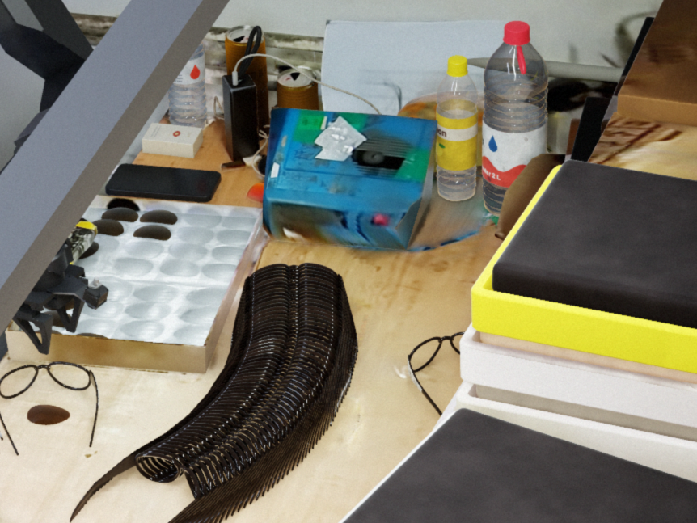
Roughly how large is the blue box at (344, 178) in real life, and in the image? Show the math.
Physical size ≈ 25.6 cm
Edges: (265, 172), (432, 185)
Size in the image = √((432 − 265)² + (185 − 172)²) = 168 px
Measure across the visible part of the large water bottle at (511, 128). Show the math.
Physical size ≈ 9.7 cm
Edges: (482, 128), (547, 129)
Size in the image = √((547 − 482)² + (129 − 128)²) = 65 px
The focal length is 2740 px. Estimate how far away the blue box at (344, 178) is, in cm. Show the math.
Depth = focal length × physical size / size in the image = 2740 × 25.6 / 168 = 417.5 cm
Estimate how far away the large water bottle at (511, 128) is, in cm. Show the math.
Depth = focal length × physical size / size in the image = 2740 × 9.7 / 65 = 408.9 cm
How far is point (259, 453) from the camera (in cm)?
365.6
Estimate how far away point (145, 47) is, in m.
2.259
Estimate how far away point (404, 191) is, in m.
4.104
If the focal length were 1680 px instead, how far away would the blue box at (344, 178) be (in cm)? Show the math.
Depth = focal length × physical size / size in the image = 1680 × 25.6 / 168 = 256.0 cm
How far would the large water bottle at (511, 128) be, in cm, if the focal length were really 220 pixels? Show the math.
Depth = focal length × physical size / size in the image = 220 × 9.7 / 65 = 32.8 cm
